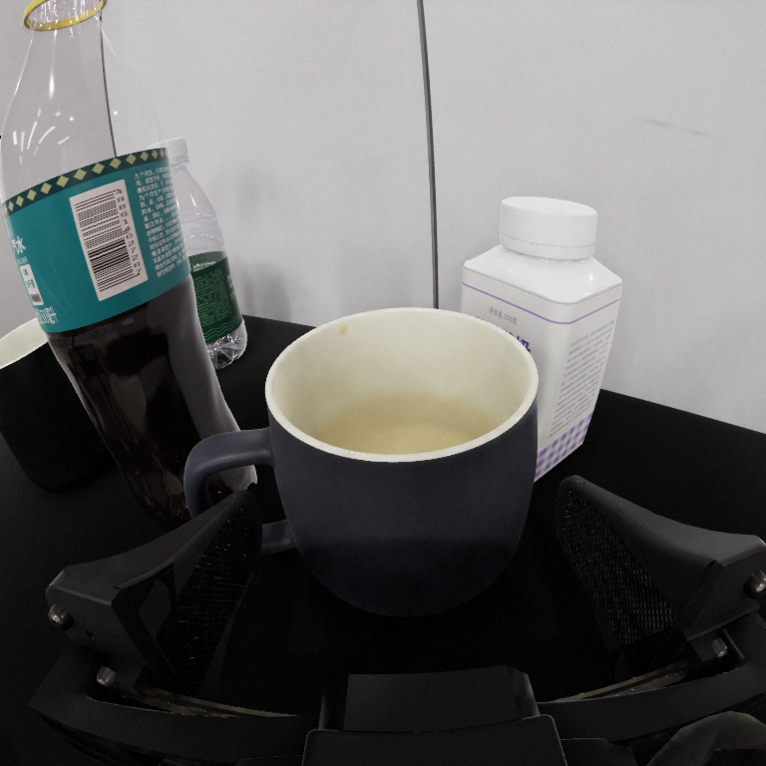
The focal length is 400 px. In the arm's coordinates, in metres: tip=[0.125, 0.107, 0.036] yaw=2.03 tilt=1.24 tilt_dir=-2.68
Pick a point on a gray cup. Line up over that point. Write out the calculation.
Gray cup: pixel (384, 427)
Spot straight below the gripper: (409, 569)
Offset right in the picture ~ -0.008 m
Offset up in the picture ~ 0.061 m
Picture right, in the arm's axes = (cos(yaw), sin(yaw)) = (cos(2.03), sin(2.03)) = (-0.443, 0.896)
Picture up, in the arm's axes = (-sin(yaw), cos(yaw)) = (-0.896, -0.443)
Move = offset right * picture right + offset up * picture up = -0.008 * (-0.443, 0.896) + 0.061 * (-0.896, -0.443) = (-0.051, -0.034) m
Goal = tip + move = (0.125, 0.107) + (-0.051, -0.034) = (0.074, 0.073) m
Distance to move = sqrt((-0.051)**2 + (-0.034)**2) = 0.061 m
Lined up before moving (within 0.02 m)? 0.061 >= 0.02, so no
